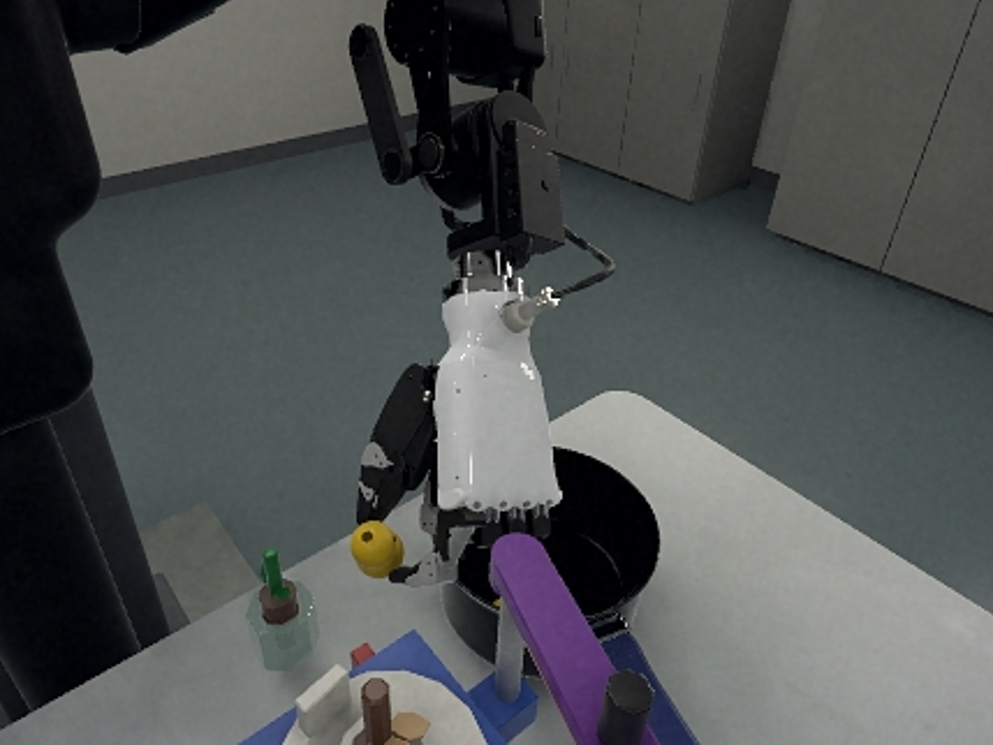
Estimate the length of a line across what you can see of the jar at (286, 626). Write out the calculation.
True size ≈ 4.7 cm
Edge pixels: (250, 635), (316, 620)
Apparent size = sqrt((316 - 250)^2 + (635 - 620)^2) = 68 px
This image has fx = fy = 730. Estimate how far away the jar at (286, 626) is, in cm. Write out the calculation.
Depth = focal length * true size / apparent size = 730 * 4.7 / 68 = 50.5 cm
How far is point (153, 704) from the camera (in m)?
0.514
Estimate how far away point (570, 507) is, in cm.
64.6
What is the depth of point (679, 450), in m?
0.748
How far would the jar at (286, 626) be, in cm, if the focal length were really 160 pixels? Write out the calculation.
Depth = focal length * true size / apparent size = 160 * 4.7 / 68 = 11.1 cm
